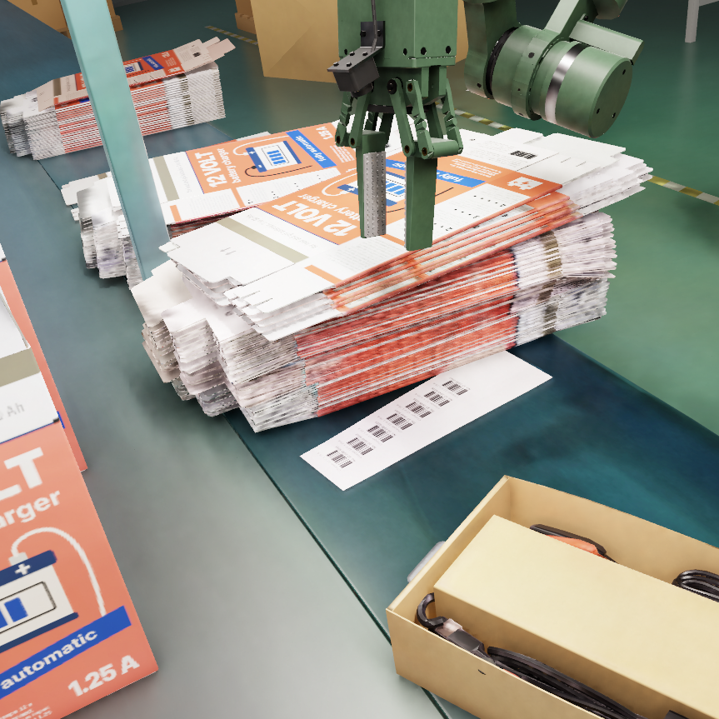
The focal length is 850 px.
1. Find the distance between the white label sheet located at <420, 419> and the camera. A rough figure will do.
Around 83 cm
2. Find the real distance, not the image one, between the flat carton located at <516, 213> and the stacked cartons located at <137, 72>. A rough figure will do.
Around 131 cm
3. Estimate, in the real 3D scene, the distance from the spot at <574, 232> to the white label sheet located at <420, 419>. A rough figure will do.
Around 24 cm
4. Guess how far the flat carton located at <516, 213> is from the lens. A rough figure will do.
Around 83 cm
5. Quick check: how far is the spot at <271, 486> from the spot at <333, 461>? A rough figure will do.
Around 6 cm
